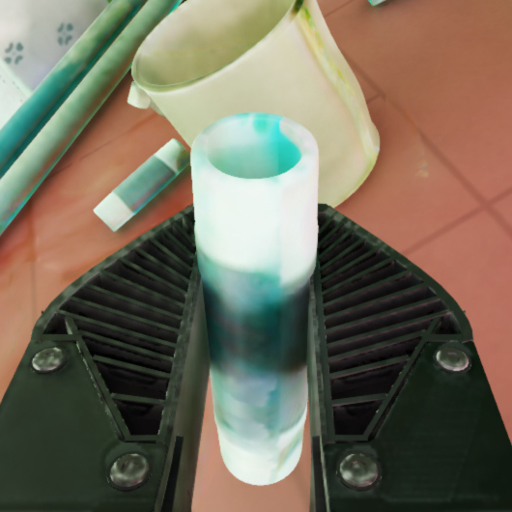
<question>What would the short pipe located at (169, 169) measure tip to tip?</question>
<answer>~69 mm</answer>
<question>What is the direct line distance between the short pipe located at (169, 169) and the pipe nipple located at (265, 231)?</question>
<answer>~331 mm</answer>
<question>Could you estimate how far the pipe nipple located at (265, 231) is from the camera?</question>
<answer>~100 mm</answer>
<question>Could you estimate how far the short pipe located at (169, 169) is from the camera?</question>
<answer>~423 mm</answer>
